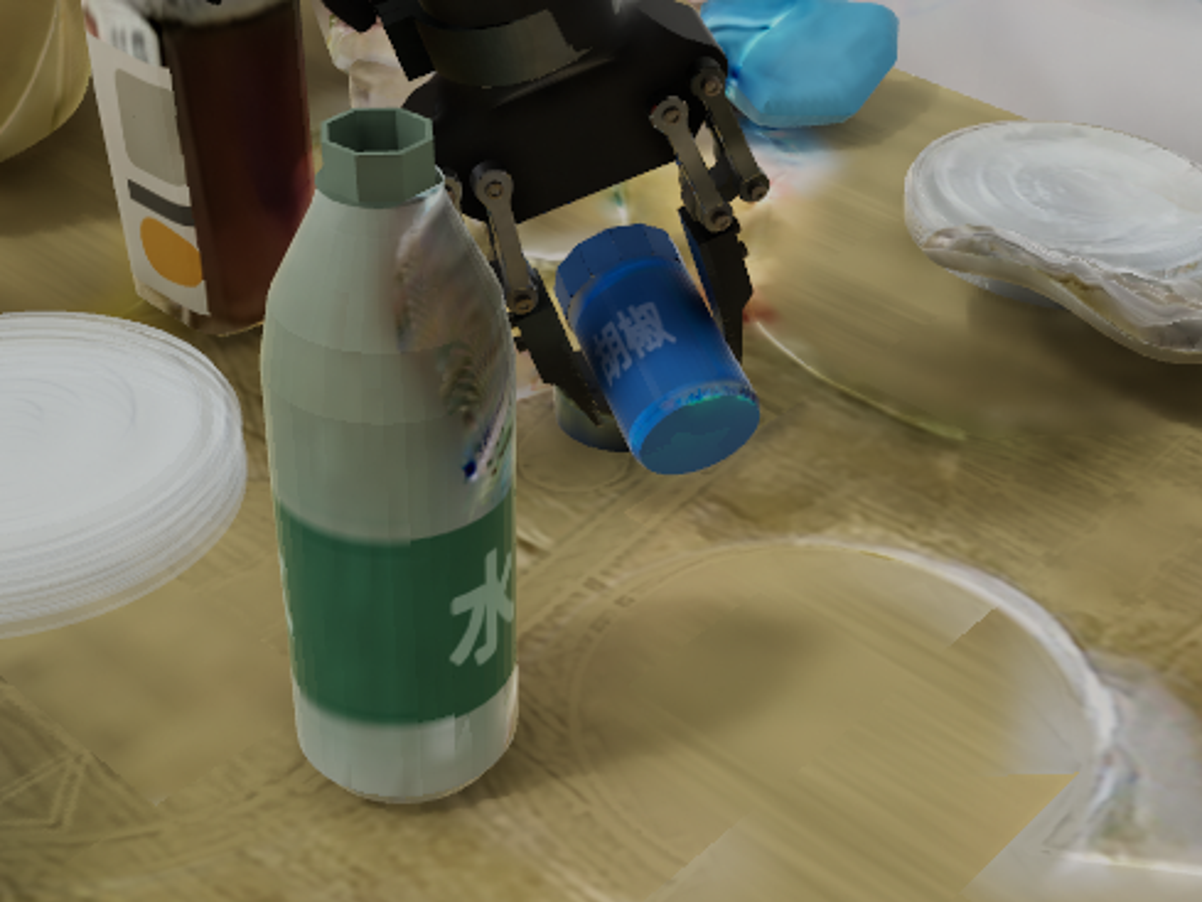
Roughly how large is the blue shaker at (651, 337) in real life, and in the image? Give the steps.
Real size ≈ 8.1 cm
Endpoints: (599, 233), (714, 464)
Size in pixels = sqrt((714 - 599)^2 + (464 - 233)^2) = 258 px
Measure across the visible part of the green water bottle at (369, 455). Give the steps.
Real size ≈ 5.7 cm
Endpoints: (268, 455), (515, 455)
Size in pixels = 515 - 268 = 247 px
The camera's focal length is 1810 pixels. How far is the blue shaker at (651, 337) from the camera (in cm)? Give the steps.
Depth = focal length * real size / size in pixels = 1810 * 8.1 / 258 = 56.8 cm
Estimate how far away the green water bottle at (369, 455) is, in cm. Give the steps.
Depth = focal length * real size / size in pixels = 1810 * 5.7 / 247 = 41.8 cm
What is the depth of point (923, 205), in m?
0.741
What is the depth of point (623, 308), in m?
0.552
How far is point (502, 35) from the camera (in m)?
0.451
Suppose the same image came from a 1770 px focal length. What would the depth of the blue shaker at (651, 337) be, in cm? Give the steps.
Depth = focal length * real size / size in pixels = 1770 * 8.1 / 258 = 55.6 cm
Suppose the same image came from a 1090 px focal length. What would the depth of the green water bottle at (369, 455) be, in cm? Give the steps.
Depth = focal length * real size / size in pixels = 1090 * 5.7 / 247 = 25.2 cm
